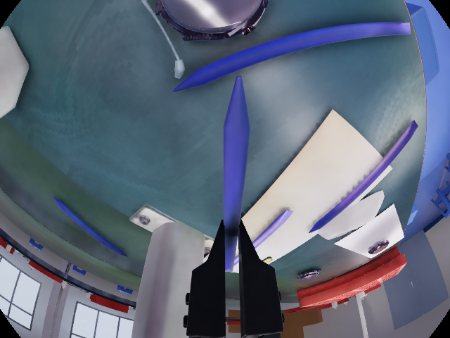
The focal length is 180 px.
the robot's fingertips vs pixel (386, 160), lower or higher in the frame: lower
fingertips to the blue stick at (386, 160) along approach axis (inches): 1.1
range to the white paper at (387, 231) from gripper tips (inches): 12.6
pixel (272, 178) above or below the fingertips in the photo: above
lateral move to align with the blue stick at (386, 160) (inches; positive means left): -5.1
